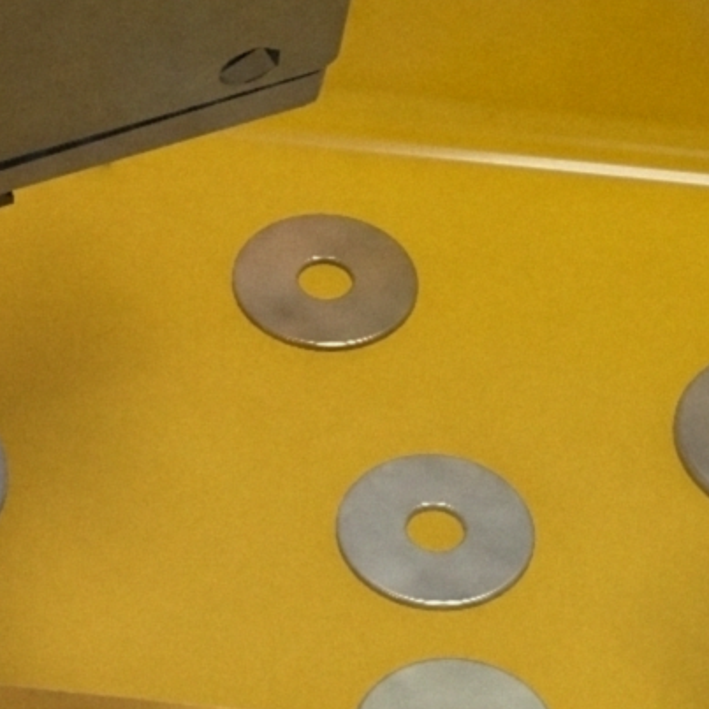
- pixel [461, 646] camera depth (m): 0.38
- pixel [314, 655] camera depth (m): 0.38
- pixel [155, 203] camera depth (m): 0.43
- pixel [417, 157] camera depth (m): 0.44
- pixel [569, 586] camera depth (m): 0.39
